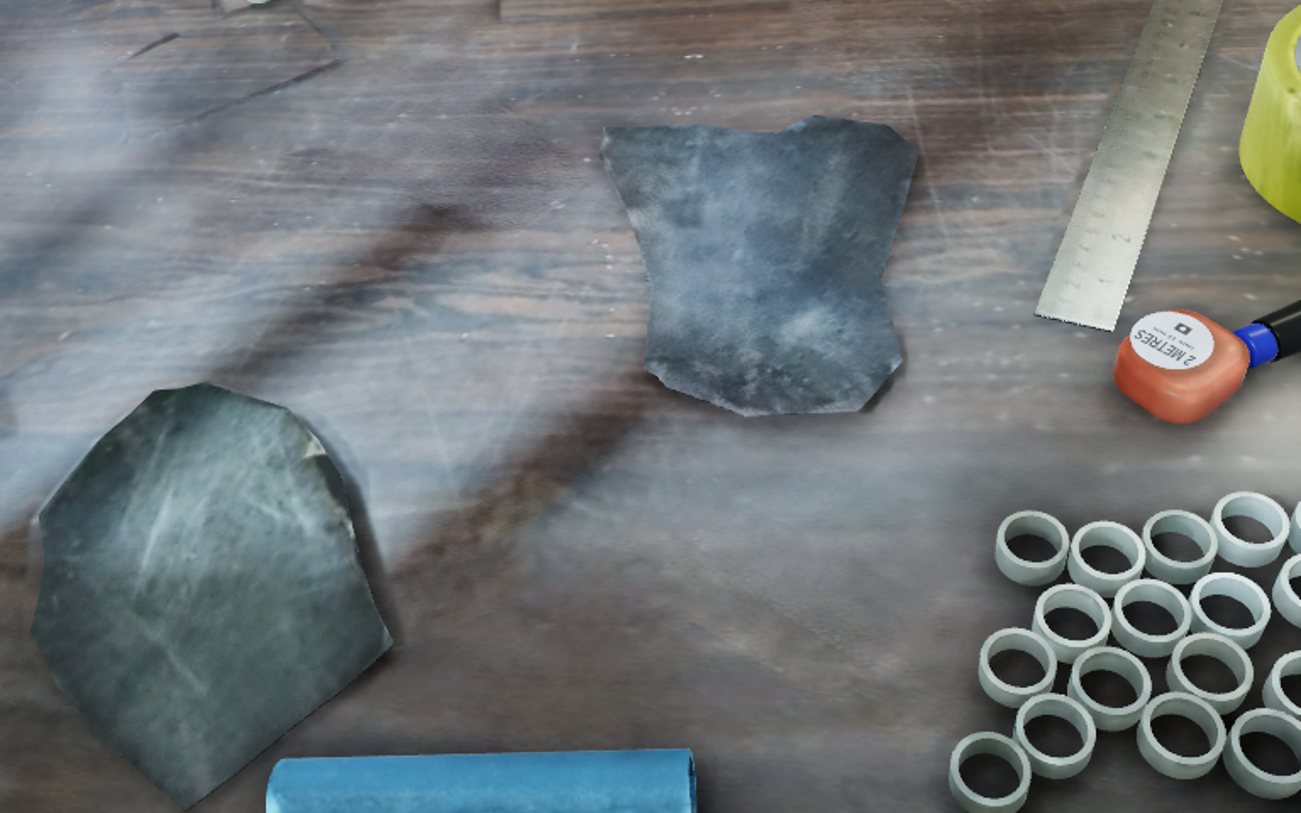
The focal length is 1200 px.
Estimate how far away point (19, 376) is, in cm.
50.0
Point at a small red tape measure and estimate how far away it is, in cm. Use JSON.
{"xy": [1190, 383], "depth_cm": 39.1}
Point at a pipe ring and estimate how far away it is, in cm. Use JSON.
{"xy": [1234, 756], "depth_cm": 31.9}
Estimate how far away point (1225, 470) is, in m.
0.386
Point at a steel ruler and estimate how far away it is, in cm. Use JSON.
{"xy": [1176, 56], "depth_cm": 51.9}
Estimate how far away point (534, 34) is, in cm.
60.8
